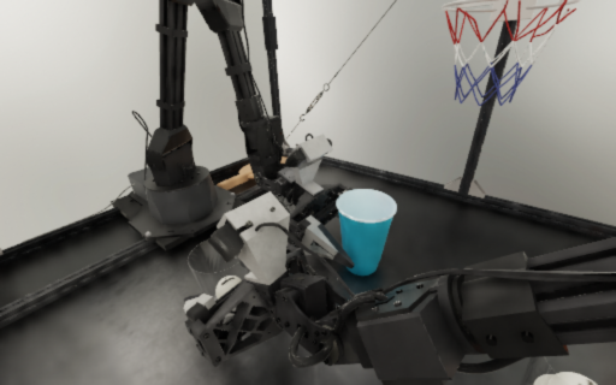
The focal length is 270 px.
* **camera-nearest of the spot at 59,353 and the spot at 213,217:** The spot at 59,353.
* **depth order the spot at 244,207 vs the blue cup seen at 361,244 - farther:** The blue cup seen at 361,244.
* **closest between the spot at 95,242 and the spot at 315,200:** The spot at 315,200.
